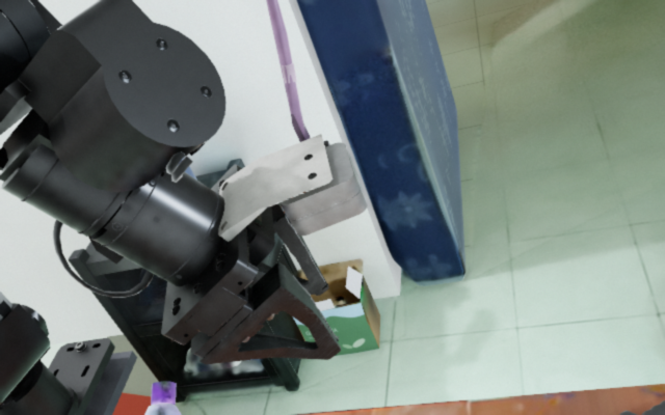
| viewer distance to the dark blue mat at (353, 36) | 137 cm. |
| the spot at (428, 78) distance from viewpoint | 187 cm. |
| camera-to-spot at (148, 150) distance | 27 cm. |
